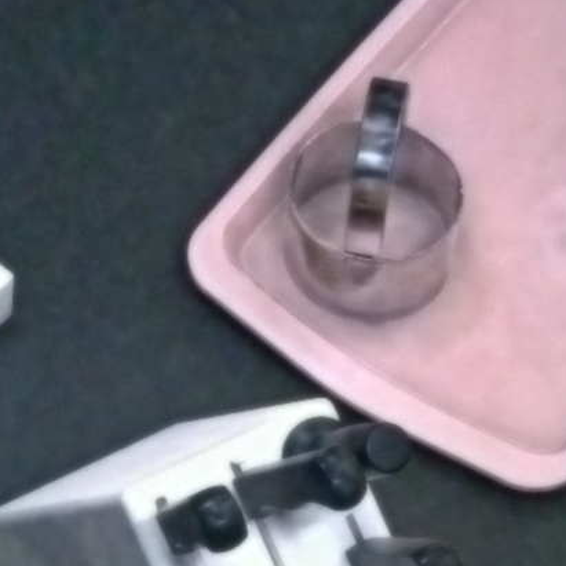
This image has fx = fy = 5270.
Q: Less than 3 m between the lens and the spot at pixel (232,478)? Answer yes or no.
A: Yes.
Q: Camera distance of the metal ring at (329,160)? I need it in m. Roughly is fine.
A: 1.7 m, roughly.
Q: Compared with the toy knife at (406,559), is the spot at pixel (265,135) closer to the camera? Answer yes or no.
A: No.
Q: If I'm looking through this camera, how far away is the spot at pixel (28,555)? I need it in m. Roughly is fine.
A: About 1.6 m.
